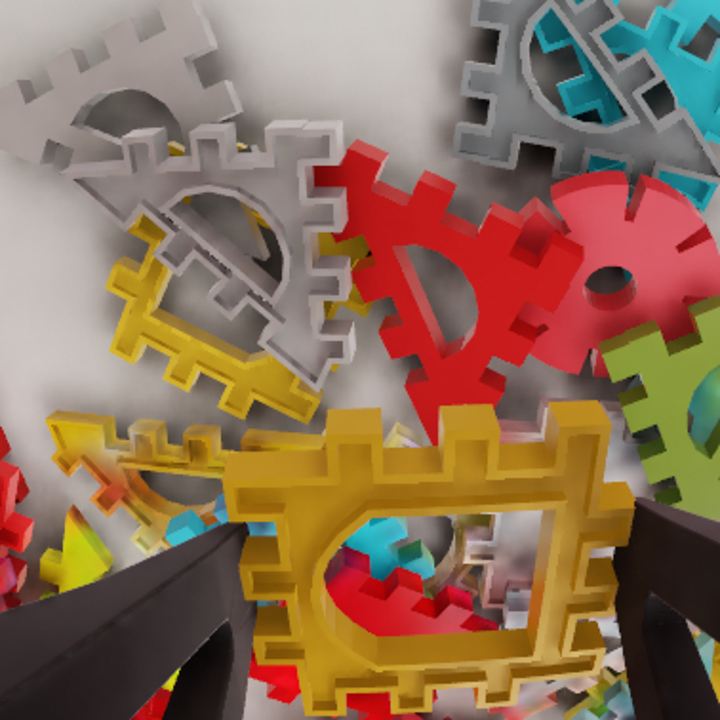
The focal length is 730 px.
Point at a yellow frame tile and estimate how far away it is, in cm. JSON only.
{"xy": [349, 469], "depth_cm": 8.5}
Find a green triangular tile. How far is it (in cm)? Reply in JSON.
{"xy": [671, 383], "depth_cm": 13.5}
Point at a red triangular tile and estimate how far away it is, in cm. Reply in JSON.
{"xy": [452, 370], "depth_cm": 14.1}
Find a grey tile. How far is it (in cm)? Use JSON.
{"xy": [273, 172], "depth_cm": 11.9}
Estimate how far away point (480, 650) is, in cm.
10.1
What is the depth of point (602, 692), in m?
0.183
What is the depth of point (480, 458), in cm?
8.5
